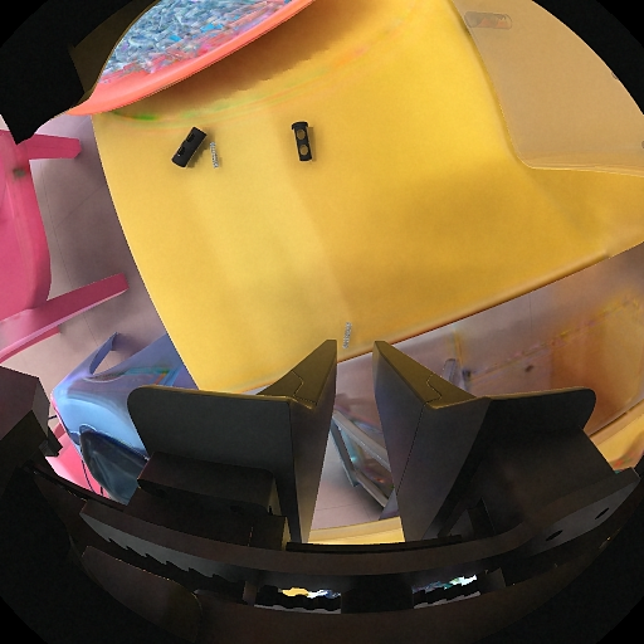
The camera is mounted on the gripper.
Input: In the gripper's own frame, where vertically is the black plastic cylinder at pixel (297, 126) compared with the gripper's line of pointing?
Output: up 8.9 cm
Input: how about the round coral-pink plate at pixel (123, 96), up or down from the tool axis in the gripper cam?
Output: up
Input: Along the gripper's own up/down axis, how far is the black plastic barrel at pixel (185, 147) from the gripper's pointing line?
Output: up 8.5 cm
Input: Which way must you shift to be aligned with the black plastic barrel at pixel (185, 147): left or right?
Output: left
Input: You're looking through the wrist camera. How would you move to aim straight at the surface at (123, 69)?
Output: left 11.4 cm, up 14.0 cm
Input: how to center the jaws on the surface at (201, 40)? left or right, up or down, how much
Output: left 6.3 cm, up 13.5 cm
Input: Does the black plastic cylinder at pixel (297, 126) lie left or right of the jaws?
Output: left
